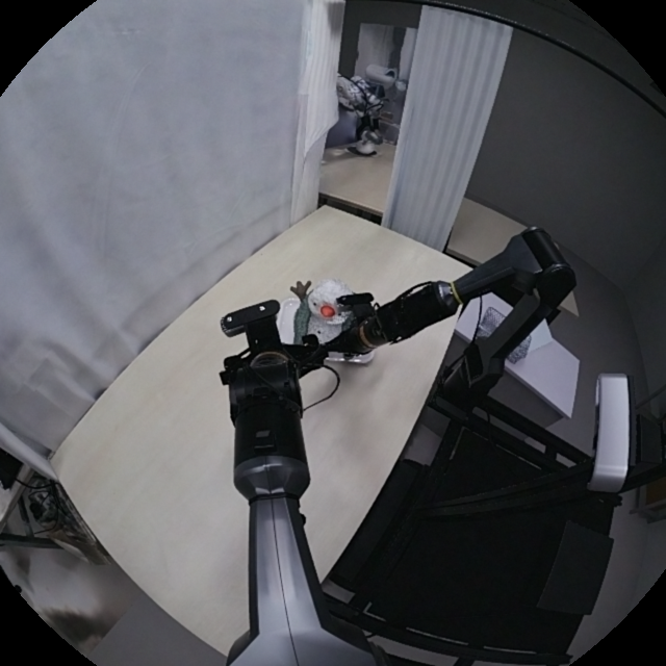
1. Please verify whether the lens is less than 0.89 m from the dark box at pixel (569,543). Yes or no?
Yes
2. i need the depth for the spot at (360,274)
The depth is 0.919 m.
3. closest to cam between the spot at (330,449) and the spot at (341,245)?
Going with the spot at (330,449).
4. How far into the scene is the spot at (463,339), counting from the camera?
Roughly 0.883 m from the viewpoint.
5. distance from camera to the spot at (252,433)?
It's about 0.188 m away.
